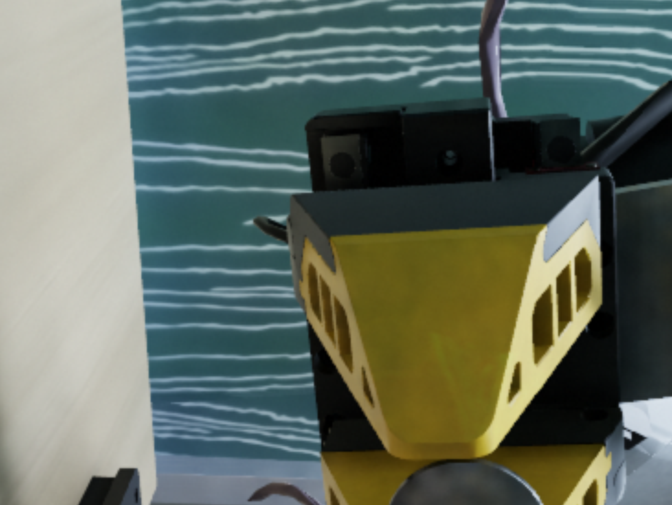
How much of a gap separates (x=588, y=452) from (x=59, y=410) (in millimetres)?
403

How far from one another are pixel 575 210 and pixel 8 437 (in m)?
0.367

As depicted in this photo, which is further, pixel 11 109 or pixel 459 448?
pixel 11 109

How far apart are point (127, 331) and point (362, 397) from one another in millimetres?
543

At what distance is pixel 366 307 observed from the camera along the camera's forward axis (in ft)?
0.515

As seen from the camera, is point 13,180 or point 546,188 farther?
point 13,180

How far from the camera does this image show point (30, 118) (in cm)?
48.9

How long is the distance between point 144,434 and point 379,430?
613 millimetres

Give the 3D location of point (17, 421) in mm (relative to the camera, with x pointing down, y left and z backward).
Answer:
(81, 153, -483)

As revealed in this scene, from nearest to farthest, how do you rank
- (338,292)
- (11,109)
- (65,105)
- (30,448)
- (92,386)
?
(338,292)
(11,109)
(30,448)
(65,105)
(92,386)

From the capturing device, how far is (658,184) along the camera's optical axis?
8.95 inches

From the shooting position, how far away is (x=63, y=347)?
1.798 feet

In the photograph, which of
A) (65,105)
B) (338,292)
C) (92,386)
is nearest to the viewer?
(338,292)

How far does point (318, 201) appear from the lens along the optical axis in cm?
19.0

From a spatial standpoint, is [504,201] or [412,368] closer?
[412,368]

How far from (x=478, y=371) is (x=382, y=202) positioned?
0.152 feet

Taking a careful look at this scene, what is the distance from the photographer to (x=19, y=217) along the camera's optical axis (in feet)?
1.568

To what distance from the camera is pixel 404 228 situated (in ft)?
0.552

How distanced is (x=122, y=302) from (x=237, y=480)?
22.1cm

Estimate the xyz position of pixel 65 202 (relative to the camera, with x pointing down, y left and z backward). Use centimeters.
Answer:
(-2.7, 14.6, -54.4)

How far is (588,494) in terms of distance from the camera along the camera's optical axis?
198 mm

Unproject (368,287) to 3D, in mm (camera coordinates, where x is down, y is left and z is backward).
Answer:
(6, -5, -159)

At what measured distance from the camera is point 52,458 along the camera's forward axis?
0.535 metres
